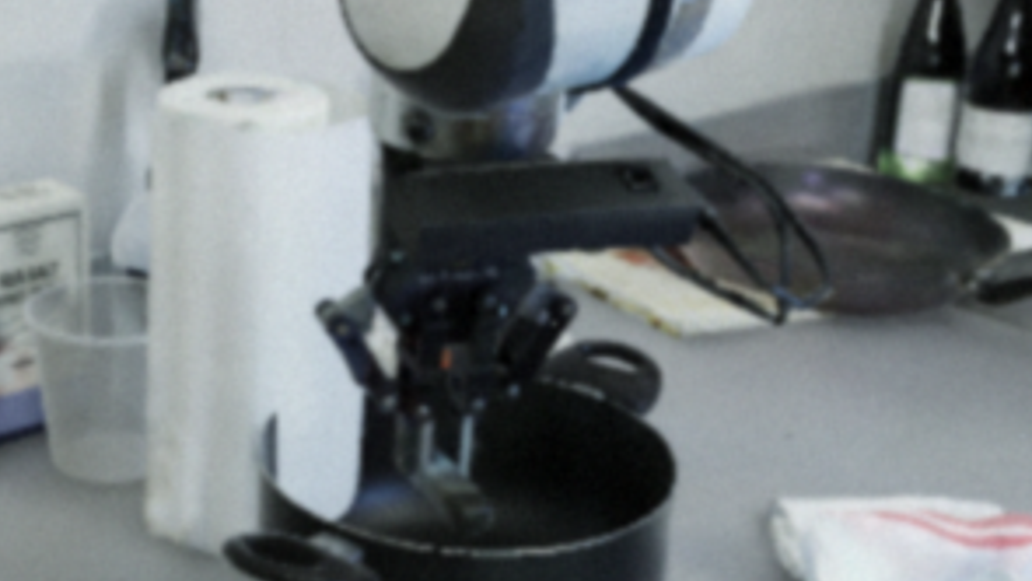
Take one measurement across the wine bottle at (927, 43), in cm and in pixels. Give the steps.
True size ≈ 6.7 cm
Edges: (899, 40), (965, 49)
Size in pixels = √((965 - 899)² + (49 - 40)²) = 67 px
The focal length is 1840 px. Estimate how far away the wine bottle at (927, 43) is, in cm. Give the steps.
Distance = focal length · true size / size in pixels = 1840 · 6.7 / 67 = 184.0 cm
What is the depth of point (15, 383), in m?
1.29
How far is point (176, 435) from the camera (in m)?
1.15
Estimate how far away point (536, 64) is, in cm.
68.2
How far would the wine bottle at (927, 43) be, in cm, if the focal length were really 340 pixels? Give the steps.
Distance = focal length · true size / size in pixels = 340 · 6.7 / 67 = 34.0 cm
